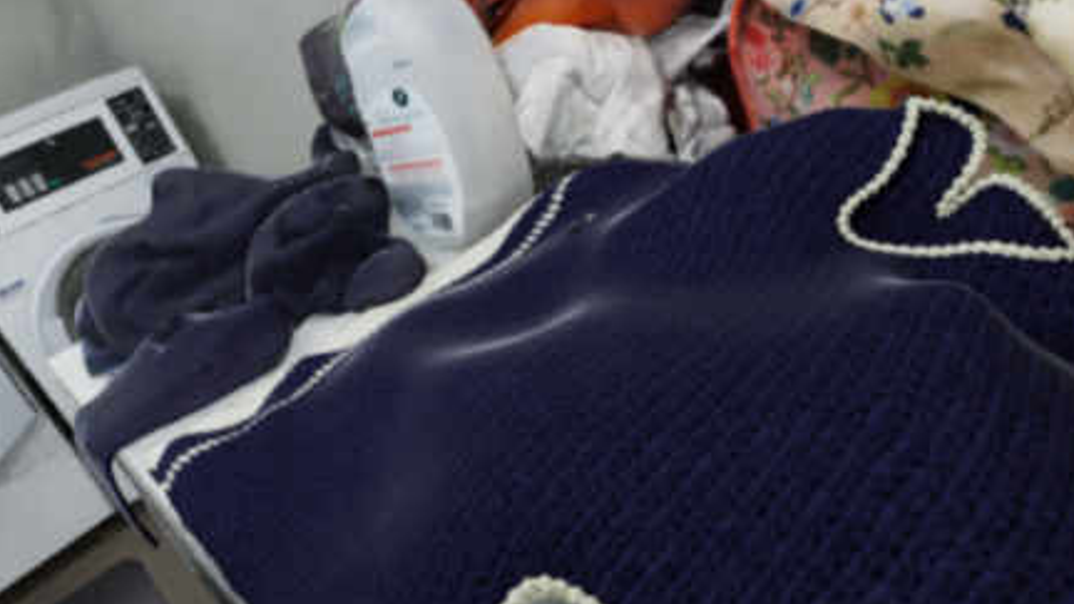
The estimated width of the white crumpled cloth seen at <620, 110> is 13.8 cm.
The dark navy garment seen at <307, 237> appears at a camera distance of 70.9 cm.
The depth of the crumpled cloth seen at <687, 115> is 71.1 cm.
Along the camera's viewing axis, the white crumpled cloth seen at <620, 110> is 68.6 cm out.
